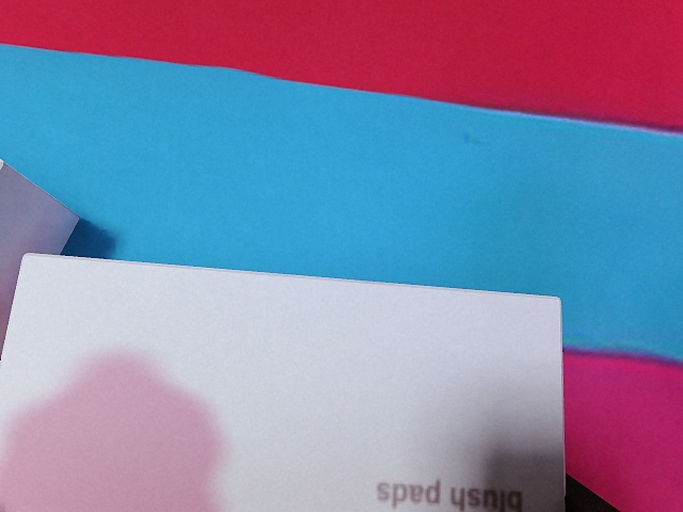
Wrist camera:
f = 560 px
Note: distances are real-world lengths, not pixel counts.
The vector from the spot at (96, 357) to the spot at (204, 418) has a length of 19 millimeters.
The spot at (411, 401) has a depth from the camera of 85 millimeters.
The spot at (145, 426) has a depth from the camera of 82 millimeters.
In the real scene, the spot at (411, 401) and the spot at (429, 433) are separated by 5 millimeters, point to point.
